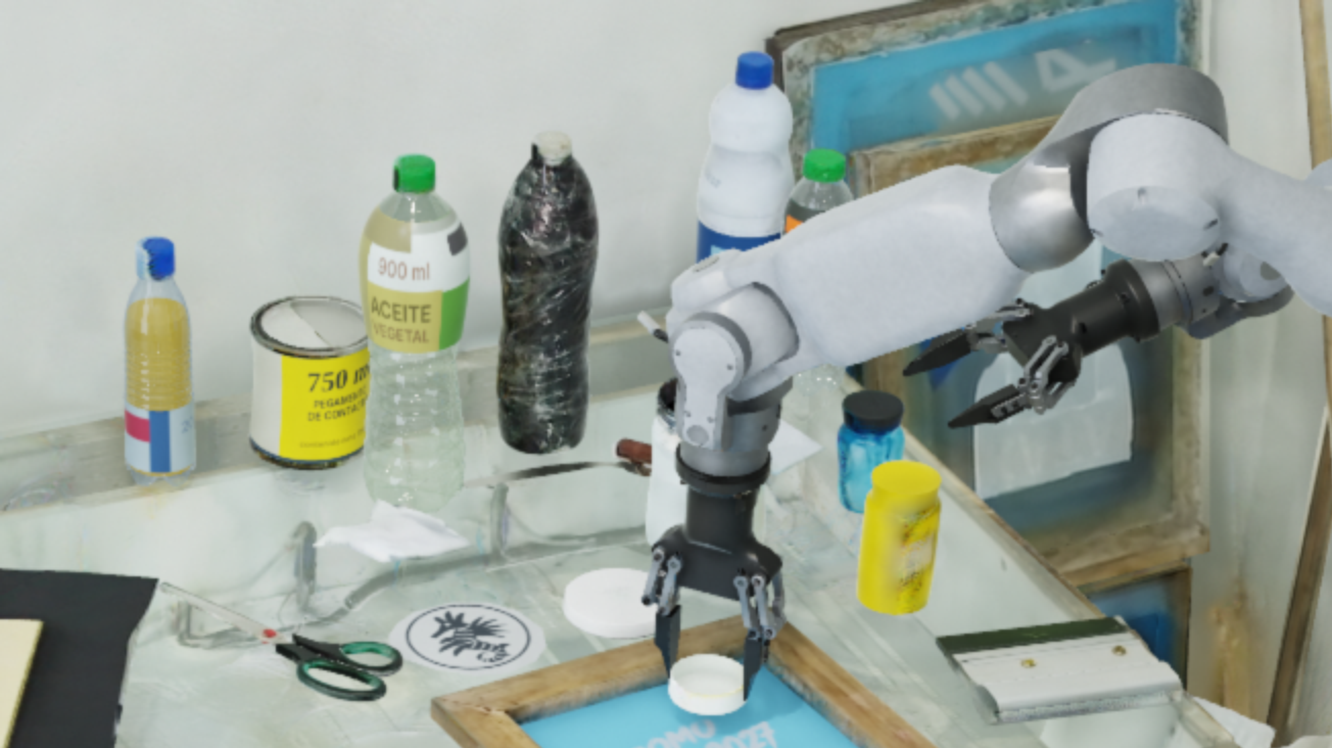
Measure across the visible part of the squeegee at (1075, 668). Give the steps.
Real size ≈ 15.5 cm
Endpoints: (962, 681), (1156, 659)
Size in pixels = sqrt((1156 - 962)^2 + (681 - 659)^2) = 195 px
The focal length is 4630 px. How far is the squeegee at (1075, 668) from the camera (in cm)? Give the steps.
Depth = focal length * real size / size in pixels = 4630 * 15.5 / 195 = 368.0 cm
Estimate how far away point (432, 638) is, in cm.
349.7
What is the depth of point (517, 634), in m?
3.51
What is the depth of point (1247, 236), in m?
3.03
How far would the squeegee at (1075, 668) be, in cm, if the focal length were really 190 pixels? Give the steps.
Depth = focal length * real size / size in pixels = 190 * 15.5 / 195 = 15.1 cm
